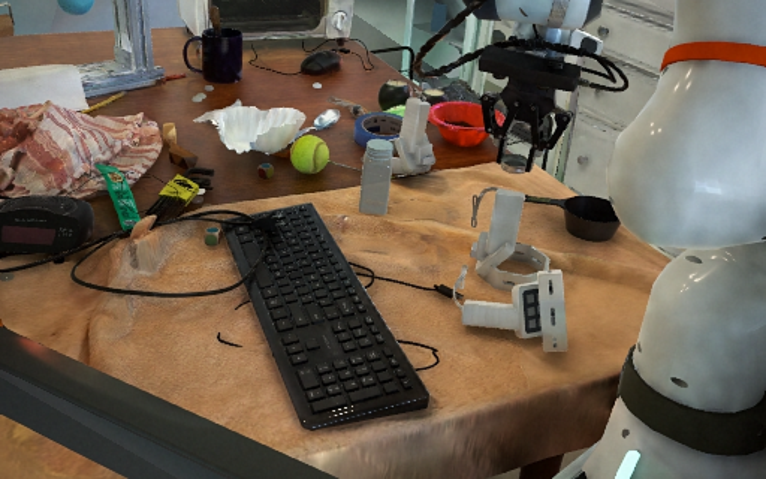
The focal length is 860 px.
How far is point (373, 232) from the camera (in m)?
1.24
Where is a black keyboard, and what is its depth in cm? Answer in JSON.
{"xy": [346, 371], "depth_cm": 92.6}
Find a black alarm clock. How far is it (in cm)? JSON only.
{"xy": [50, 226], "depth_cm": 112.3}
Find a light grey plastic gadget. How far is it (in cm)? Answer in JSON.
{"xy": [413, 144], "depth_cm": 141.7}
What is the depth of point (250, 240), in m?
1.17
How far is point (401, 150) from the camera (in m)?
1.42
